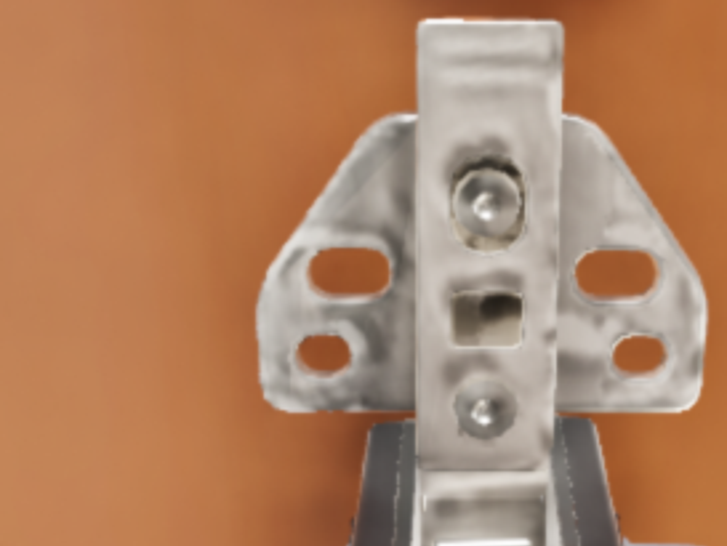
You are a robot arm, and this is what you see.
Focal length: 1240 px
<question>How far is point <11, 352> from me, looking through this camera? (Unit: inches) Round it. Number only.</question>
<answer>8</answer>
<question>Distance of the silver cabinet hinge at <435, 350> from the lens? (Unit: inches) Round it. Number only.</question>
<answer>6</answer>
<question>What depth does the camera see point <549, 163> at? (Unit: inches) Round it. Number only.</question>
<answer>5</answer>
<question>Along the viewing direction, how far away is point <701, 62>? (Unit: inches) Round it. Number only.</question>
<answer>7</answer>
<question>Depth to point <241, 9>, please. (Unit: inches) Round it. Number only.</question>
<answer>7</answer>
